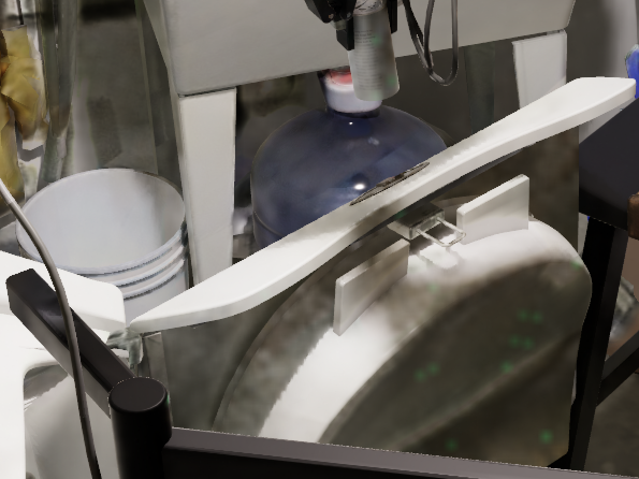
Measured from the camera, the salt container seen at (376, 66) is 7 feet away.
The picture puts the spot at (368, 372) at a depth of 7 feet.
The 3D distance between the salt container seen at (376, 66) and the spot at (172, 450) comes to 3 feet.
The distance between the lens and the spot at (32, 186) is 11 feet.
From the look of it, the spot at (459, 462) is 4 feet from the camera.
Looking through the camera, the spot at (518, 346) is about 7 feet away.
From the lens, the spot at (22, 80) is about 11 feet away.
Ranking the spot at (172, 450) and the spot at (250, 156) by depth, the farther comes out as the spot at (250, 156).
